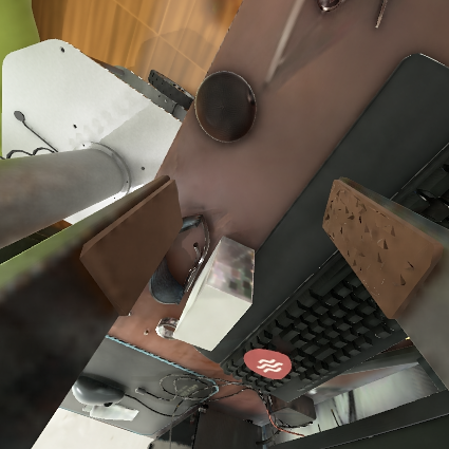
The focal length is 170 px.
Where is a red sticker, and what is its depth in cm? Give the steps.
Location: (267, 362)
Edge pixels: (244, 357), (290, 369)
Span in the image = sqrt((290 - 244)**2 + (369 - 357)**2) = 48 px
Real span ~ 7.2 cm
Distance = focal length * real span / span in the image = 170 * 7.2 / 48 = 25.5 cm
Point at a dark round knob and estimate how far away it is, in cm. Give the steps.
Location: (232, 104)
Edge pixels: (195, 106), (256, 106)
Span in the image = 256 - 195 = 61 px
Real span ~ 5.3 cm
Distance = focal length * real span / span in the image = 170 * 5.3 / 61 = 14.8 cm
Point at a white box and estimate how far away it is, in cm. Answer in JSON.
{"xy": [210, 311], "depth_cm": 16.3}
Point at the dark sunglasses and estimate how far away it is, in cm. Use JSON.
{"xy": [165, 281], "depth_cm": 23.9}
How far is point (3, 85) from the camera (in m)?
0.486
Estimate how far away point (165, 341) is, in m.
0.334
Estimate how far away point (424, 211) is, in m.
0.155
